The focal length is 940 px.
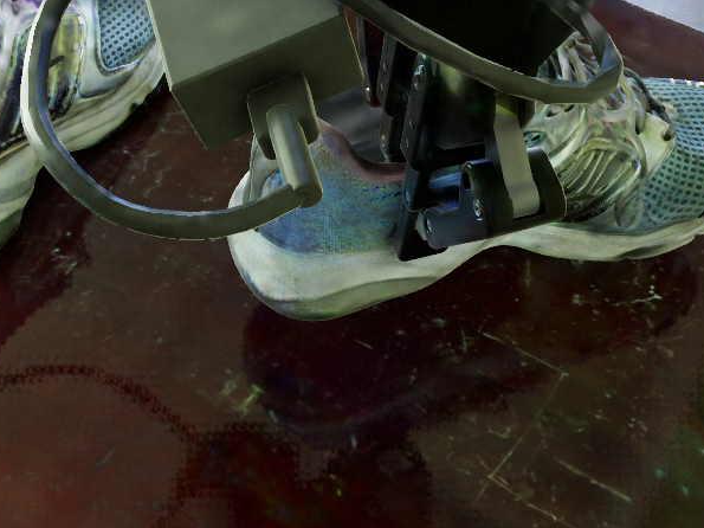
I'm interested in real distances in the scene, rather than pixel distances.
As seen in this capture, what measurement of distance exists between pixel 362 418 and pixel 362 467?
0.023 meters

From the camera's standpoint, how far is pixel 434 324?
0.466 metres

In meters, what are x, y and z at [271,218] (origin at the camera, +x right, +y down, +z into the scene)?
(-0.014, -0.008, 0.166)

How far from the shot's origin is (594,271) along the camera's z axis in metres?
0.487

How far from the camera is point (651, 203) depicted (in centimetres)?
41.2

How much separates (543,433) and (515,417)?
0.58 inches

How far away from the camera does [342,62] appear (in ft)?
0.615

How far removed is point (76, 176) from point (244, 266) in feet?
0.772

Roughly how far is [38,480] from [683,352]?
1.012ft

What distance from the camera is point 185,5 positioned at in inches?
7.49

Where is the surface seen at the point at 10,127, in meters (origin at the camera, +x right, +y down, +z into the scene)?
(-0.165, -0.066, 0.453)

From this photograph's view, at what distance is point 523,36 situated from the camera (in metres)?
0.254

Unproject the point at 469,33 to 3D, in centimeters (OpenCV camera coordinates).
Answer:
(3.2, -6.2, 25.1)

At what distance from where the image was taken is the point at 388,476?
0.423 metres

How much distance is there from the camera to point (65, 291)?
1.535 feet

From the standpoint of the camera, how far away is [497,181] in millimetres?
279
